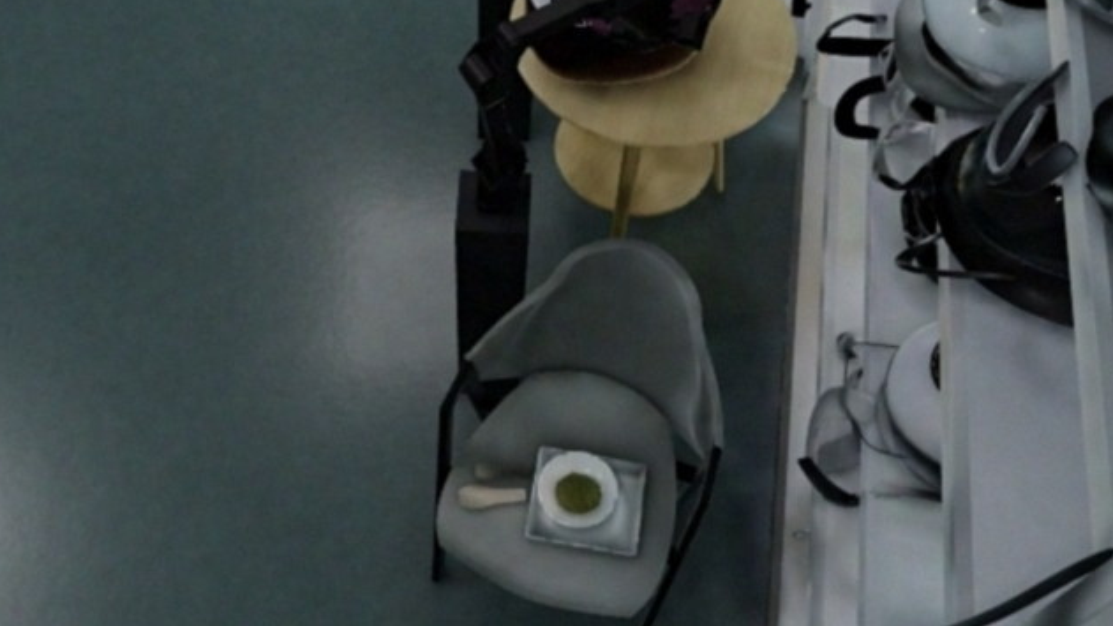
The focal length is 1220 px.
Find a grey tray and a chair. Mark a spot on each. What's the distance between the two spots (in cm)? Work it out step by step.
Grey tray: at (628, 480), depth ≈ 231.9 cm
Chair: at (600, 342), depth ≈ 240.5 cm
Difference in the image plane ≈ 25.9 cm
Depth difference = 240.5 - 231.9 = 8.6 cm
Straight-line distance = √(difference in the image plane² + depth difference²) = √(25.9² + 8.6²) = 27.3 cm
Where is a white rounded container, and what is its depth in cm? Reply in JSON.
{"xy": [907, 431], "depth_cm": 196.8}
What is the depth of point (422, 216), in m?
3.165
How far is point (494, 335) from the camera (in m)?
2.269
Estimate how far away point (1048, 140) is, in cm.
165.9
